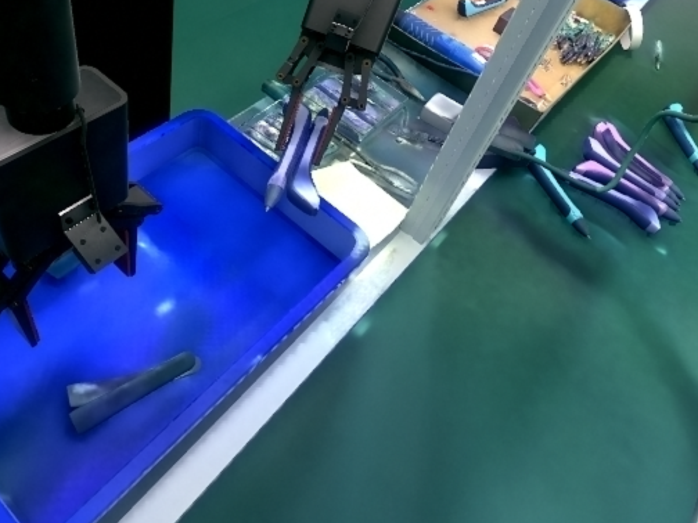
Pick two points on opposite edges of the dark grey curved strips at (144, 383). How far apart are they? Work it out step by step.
Physical size ≈ 12.6 cm
Endpoints: (73, 425), (193, 356)
Size in pixels = √((193 − 73)² + (425 − 356)²) = 138 px
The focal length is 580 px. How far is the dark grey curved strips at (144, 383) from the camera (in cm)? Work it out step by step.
Distance = focal length × physical size / size in pixels = 580 × 12.6 / 138 = 53.0 cm
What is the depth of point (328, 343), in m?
0.65
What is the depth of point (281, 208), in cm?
74.5
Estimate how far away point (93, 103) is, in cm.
34.8
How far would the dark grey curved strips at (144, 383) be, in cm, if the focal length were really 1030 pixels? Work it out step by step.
Distance = focal length × physical size / size in pixels = 1030 × 12.6 / 138 = 94.0 cm
